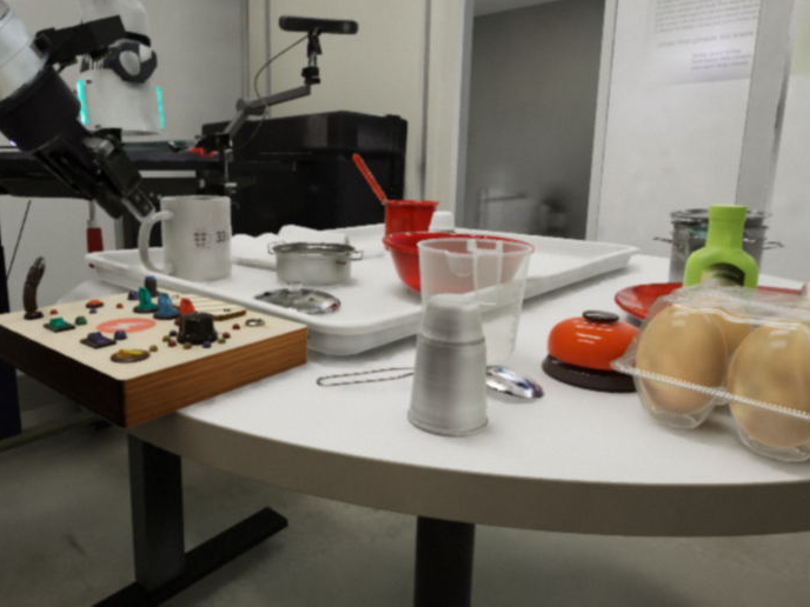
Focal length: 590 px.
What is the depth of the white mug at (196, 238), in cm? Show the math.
True size ≈ 10.7 cm
Opposite edges: (139, 238), (230, 238)
Size in pixels = 230 − 139 = 91 px
Depth = focal length × true size / size in pixels = 590 × 10.7 / 91 = 69.4 cm
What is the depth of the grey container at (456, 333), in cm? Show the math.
True size ≈ 7.6 cm
Opposite edges: (447, 294), (447, 436)
Size in pixels = 436 − 294 = 142 px
Depth = focal length × true size / size in pixels = 590 × 7.6 / 142 = 31.6 cm
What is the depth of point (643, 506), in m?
0.271
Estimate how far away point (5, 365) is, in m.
1.706
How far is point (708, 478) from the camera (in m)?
0.275
